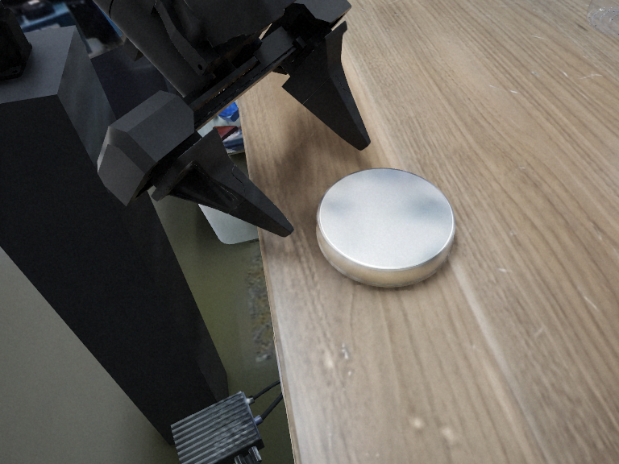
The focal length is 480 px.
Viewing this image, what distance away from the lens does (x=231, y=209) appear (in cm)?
27.5

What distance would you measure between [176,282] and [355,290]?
58.1 cm

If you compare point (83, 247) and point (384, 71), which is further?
point (83, 247)

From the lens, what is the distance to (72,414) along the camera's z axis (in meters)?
1.134

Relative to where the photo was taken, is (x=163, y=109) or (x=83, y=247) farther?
(x=83, y=247)

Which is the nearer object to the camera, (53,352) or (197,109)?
(197,109)

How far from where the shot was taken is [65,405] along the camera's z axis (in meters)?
1.150

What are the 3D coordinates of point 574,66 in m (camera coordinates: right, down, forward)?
(0.224, -0.140, 0.408)

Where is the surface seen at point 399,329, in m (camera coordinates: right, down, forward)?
(0.047, 0.052, 0.254)

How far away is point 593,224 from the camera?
293mm

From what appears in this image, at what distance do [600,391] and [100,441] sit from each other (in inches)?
44.40

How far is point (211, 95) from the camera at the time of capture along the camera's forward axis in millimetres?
259

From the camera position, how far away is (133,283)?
0.646 metres

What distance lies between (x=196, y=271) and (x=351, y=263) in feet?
3.882

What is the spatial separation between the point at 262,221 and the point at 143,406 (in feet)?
2.535

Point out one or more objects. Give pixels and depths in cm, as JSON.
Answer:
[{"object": "jar lid", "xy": [393, 221], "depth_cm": 28.4}]

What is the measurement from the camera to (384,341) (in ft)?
0.821

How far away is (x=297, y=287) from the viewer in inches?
10.88
